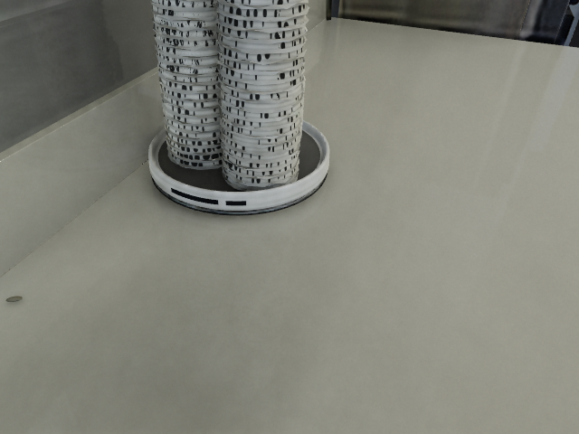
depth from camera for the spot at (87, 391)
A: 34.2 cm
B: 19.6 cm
A
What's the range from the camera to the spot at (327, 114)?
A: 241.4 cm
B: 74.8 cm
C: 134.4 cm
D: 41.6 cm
B
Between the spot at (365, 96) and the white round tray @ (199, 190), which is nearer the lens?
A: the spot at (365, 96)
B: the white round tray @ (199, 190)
B
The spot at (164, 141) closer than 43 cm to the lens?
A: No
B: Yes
A
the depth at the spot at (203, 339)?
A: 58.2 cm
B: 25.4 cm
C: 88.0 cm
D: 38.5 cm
D
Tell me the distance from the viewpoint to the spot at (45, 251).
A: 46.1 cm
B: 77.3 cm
A
